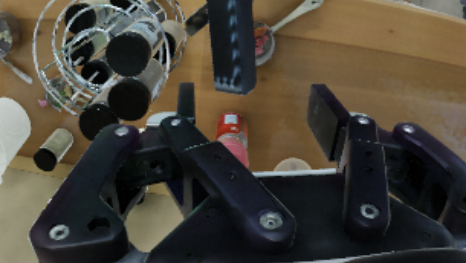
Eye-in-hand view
1. Gripper pointing at the spot at (187, 48) with under 2 inches of offset from its axis? Answer yes or no.
No
2. Is the spot at (197, 26) leftward or rightward of the gripper?
Left
3. The metal spice rack seen at (153, 8) sideways from the fingers: how far?
3.5 inches to the left
4. If the hand keeps moving straight where it points, how far until the fingertips are level with the metal spice rack seen at (153, 8)?
15.5 inches
